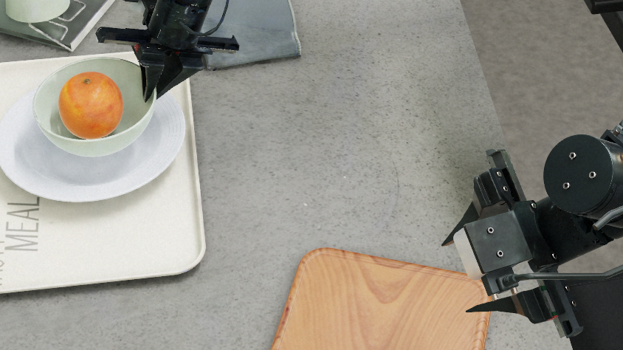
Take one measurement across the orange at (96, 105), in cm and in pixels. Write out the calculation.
Actual size ~ 7.3 cm
Edges: (58, 105), (123, 105)
Apparent size = 123 - 58 = 65 px
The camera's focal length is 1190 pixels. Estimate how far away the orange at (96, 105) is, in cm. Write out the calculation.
Depth = focal length * actual size / apparent size = 1190 * 7.3 / 65 = 133.6 cm
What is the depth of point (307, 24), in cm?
164.2
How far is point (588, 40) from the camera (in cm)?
288.8
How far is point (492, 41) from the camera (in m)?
2.881
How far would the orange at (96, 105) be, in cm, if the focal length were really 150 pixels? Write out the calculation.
Depth = focal length * actual size / apparent size = 150 * 7.3 / 65 = 16.8 cm
